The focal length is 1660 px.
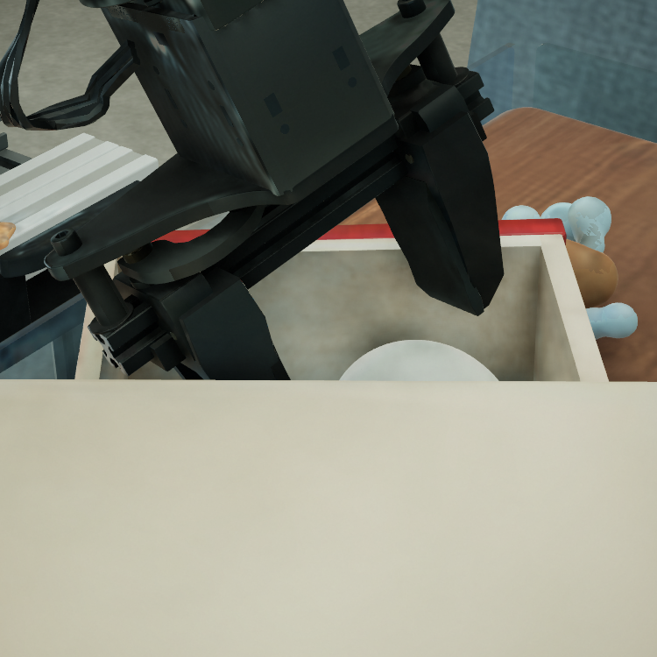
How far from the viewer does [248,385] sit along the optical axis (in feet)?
1.04

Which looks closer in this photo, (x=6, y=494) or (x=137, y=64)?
(x=6, y=494)

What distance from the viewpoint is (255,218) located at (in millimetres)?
326

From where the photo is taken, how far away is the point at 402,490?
0.29 meters

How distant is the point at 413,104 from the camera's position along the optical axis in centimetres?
34.8

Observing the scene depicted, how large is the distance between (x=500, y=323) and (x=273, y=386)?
0.10 meters

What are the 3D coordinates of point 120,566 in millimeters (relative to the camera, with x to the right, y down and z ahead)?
(-34, 39, 272)

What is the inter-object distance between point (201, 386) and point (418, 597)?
71mm

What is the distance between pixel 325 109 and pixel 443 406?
0.06 m

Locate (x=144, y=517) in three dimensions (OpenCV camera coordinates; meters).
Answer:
(-0.031, 0.032, 0.282)

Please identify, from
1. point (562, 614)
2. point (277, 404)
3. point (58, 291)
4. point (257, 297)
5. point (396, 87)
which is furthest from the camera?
point (58, 291)

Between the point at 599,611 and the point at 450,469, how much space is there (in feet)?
0.14

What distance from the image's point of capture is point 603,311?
1.603 feet

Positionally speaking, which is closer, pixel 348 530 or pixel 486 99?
pixel 348 530

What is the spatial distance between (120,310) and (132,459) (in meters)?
0.04

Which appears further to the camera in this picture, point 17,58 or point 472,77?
point 472,77

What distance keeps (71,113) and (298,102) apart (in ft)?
0.16

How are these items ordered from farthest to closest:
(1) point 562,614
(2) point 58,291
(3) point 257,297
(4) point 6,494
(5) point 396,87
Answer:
1. (2) point 58,291
2. (3) point 257,297
3. (5) point 396,87
4. (4) point 6,494
5. (1) point 562,614

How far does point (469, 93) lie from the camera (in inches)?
14.05

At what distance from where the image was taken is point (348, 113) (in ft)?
1.01

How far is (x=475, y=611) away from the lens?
262 mm

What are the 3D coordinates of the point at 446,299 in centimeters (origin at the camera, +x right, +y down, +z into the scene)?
(2.7, -0.7, 37.5)

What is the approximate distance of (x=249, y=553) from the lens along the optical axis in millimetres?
274
